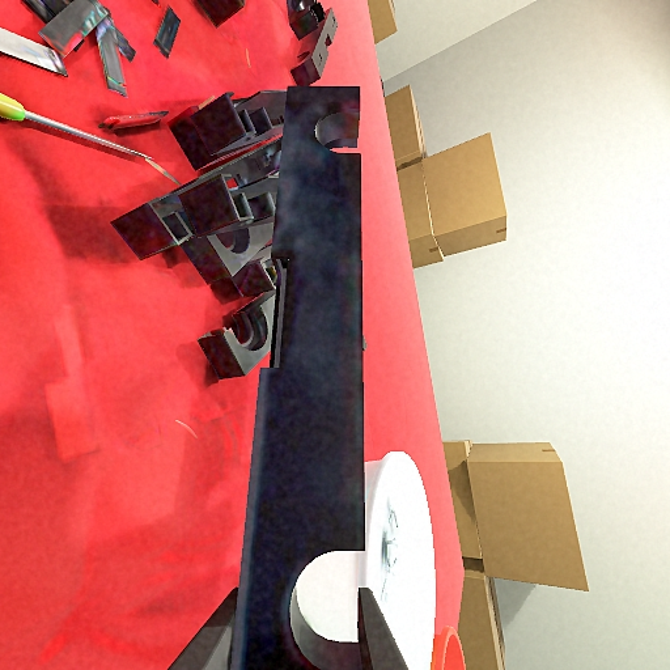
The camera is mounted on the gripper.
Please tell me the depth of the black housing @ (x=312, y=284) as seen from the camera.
0.098 m
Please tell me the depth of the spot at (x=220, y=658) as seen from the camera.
0.063 m
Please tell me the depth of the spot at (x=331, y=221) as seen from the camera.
0.106 m
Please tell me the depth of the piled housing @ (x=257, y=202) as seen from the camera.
0.183 m
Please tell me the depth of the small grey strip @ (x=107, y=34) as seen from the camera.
0.167 m
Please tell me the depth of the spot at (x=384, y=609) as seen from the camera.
0.196 m
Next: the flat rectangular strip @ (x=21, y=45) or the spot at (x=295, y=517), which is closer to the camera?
The spot at (x=295, y=517)
